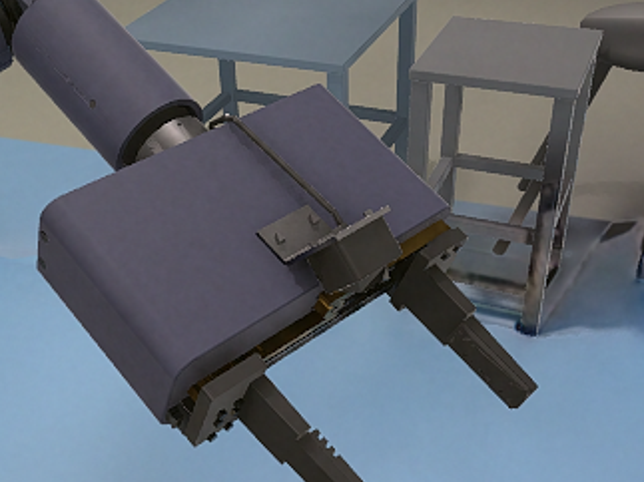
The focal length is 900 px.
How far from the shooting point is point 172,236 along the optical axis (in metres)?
0.332

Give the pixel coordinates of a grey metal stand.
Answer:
[539,58]

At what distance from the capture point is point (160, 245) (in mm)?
327

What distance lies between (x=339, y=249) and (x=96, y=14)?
169 mm

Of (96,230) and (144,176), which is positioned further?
(144,176)

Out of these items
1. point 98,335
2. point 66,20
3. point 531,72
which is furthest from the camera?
point 531,72

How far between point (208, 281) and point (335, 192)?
0.074m

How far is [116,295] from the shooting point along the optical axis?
0.312 metres

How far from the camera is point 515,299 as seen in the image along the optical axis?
1.786m

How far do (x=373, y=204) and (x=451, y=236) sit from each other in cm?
3.6

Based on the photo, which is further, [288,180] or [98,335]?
[288,180]

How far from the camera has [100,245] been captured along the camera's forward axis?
1.049 ft

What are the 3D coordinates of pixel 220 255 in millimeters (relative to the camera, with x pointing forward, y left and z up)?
(332, 37, -6)

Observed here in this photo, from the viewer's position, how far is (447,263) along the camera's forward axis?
39.2cm

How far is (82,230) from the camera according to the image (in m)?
0.322

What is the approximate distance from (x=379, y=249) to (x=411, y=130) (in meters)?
1.375

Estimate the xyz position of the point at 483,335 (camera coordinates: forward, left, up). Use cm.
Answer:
(36.5, -6.4, -3.8)

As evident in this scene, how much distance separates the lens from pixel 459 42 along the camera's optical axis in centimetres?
171.0
